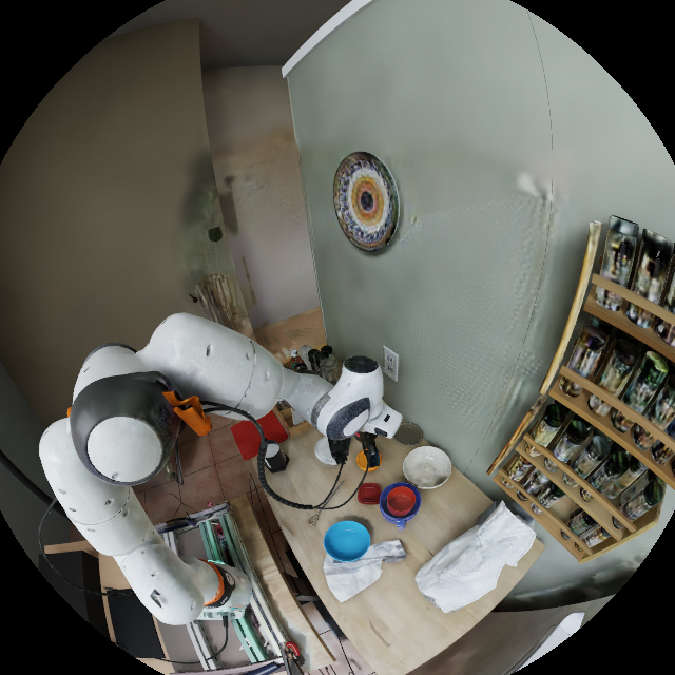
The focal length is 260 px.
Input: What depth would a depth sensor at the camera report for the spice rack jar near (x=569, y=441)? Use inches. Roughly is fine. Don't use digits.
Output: Ten inches.
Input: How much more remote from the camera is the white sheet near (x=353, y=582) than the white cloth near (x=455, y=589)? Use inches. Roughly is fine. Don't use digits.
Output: Four inches.
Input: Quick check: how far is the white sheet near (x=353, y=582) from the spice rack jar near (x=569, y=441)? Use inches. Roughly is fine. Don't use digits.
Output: Twenty-two inches.
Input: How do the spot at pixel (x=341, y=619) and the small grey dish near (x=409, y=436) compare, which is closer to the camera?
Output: The spot at pixel (x=341, y=619).
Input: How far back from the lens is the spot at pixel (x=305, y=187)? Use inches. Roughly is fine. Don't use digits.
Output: Thirty-four inches.
